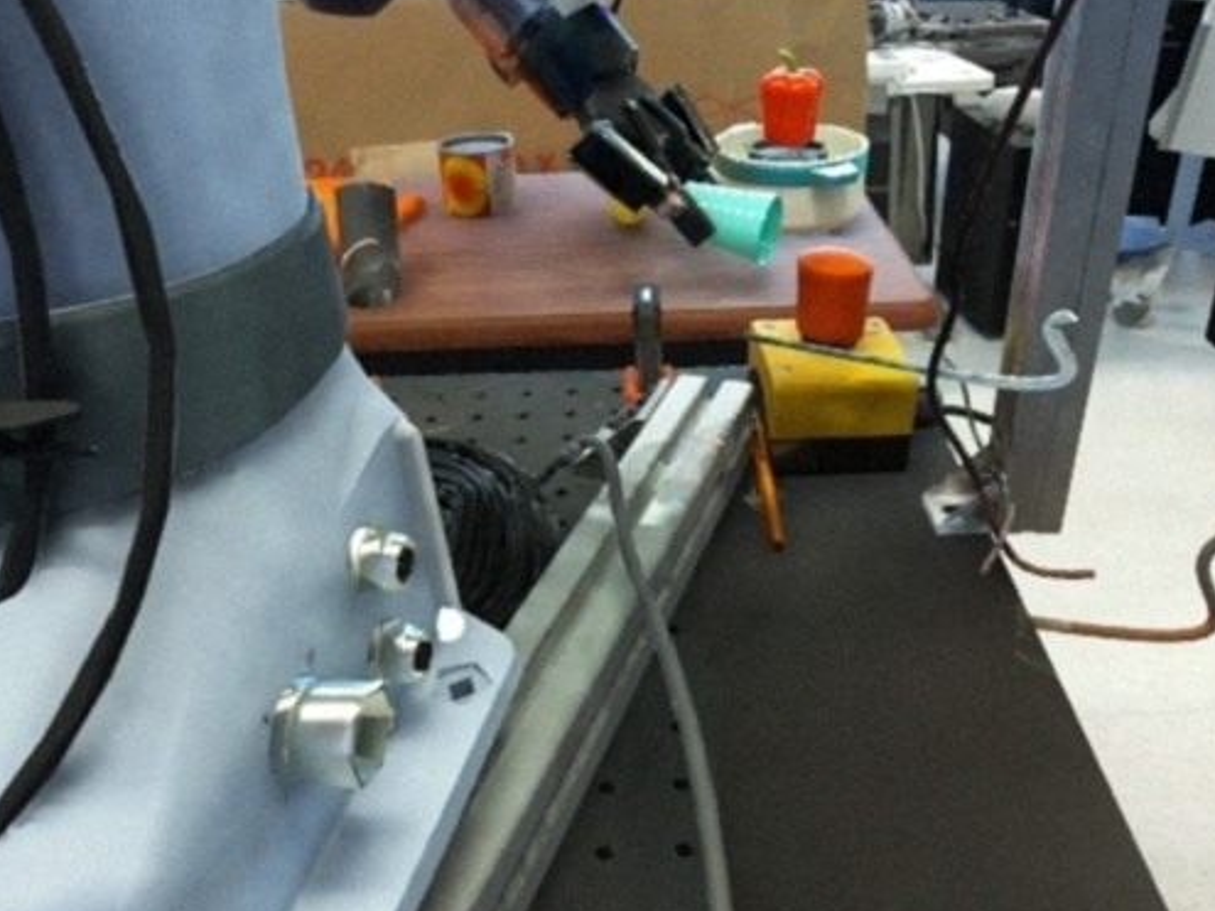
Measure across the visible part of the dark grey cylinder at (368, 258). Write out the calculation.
True size ~ 8.9 cm
Edge pixels: (364, 182), (372, 309)
Apparent size = sqrt((372 - 364)**2 + (309 - 182)**2) = 127 px
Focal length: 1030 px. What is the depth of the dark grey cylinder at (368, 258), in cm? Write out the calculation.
Depth = focal length * true size / apparent size = 1030 * 8.9 / 127 = 72.2 cm
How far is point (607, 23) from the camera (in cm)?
68.3
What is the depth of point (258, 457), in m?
0.223
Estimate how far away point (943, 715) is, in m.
0.385
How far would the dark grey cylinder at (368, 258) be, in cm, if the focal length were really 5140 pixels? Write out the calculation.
Depth = focal length * true size / apparent size = 5140 * 8.9 / 127 = 360.2 cm
